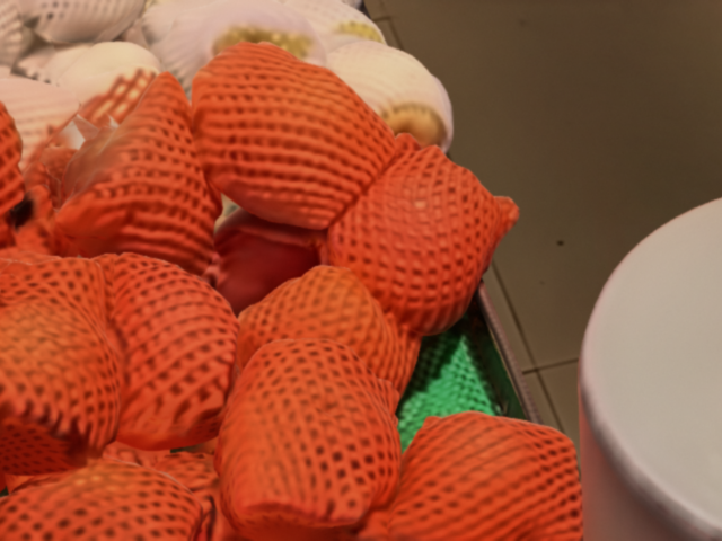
What's the camera depth reading for the netted fruit near (12, 396)?
62.2 centimeters
What's the camera depth reading for the spot at pixel (228, 416)?
68.9 centimeters
What's the camera depth reading for the spot at pixel (397, 278)?
76.1 centimeters
